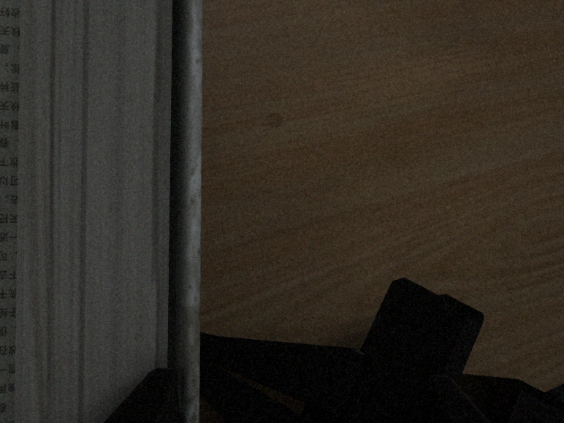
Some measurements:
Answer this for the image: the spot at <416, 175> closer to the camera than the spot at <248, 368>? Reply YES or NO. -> NO
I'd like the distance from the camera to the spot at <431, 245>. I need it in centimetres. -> 34.4 cm
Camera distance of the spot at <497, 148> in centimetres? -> 36.0 cm
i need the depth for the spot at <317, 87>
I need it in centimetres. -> 32.1 cm
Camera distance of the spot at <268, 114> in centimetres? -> 31.2 cm
